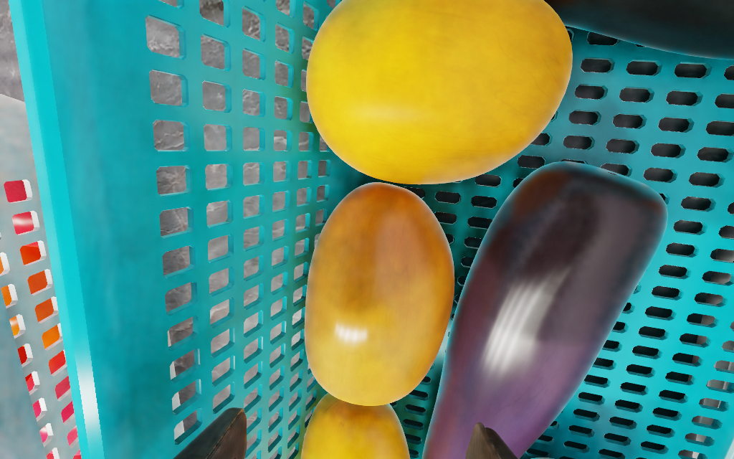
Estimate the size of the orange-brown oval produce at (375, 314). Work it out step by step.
Real size ≈ 8.4 cm
Opposite edges: (361, 405), (397, 186)
Apparent size = √((397 − 361)² + (405 − 186)²) = 222 px
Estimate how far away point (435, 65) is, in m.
0.087
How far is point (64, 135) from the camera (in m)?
0.064
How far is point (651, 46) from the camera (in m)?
0.115
